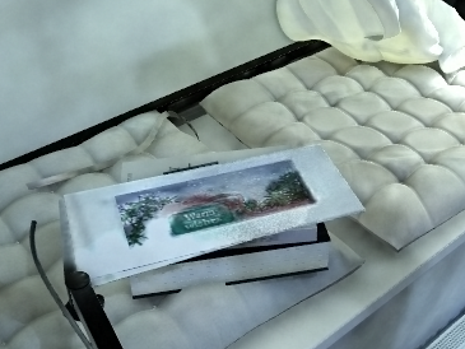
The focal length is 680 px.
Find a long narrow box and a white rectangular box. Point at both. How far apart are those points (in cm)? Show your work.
Long narrow box: pixel (145, 168), depth ≈ 78.4 cm
White rectangular box: pixel (124, 240), depth ≈ 68.8 cm
Offset across the image ≈ 6.7 cm
Depth offset = 78.4 - 68.8 = 9.6 cm
Straight-line distance = √(offset across the image² + depth offset²) = √(6.7² + 9.6²) = 11.7 cm
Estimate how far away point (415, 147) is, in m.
0.963
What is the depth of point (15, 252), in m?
0.777
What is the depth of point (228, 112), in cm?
104.4
